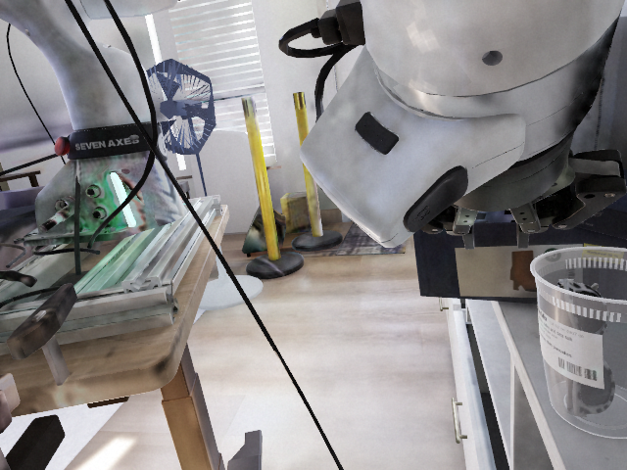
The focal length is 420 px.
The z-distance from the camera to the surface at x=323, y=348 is 1663 millimetres.
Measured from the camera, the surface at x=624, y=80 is 739 millimetres away.
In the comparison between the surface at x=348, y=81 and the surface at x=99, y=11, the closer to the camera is the surface at x=348, y=81.
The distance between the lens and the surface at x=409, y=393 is 1343 millimetres.
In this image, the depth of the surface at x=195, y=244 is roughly 619 millimetres.
